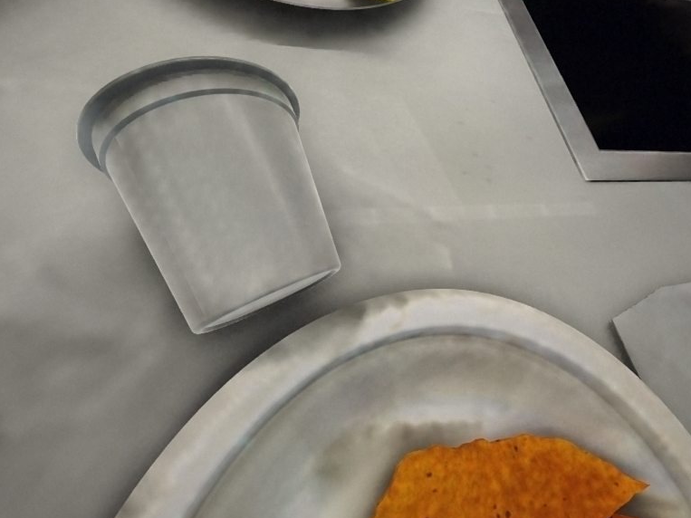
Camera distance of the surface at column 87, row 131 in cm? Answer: 7
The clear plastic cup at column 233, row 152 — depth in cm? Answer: 6
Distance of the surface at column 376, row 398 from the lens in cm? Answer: 8
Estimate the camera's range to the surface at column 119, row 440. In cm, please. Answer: 8
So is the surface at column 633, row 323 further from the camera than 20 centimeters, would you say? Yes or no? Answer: No.
